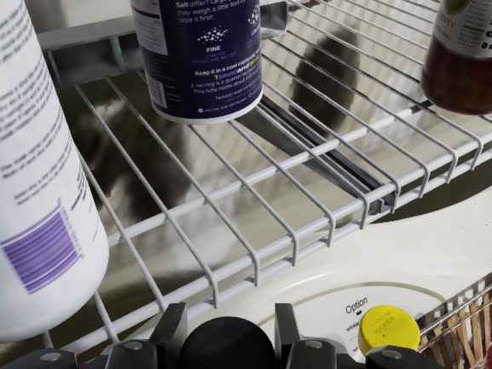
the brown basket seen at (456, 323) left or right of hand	right
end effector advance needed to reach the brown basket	0.276 m
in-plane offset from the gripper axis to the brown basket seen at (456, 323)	right by 0.208 m and down by 0.101 m
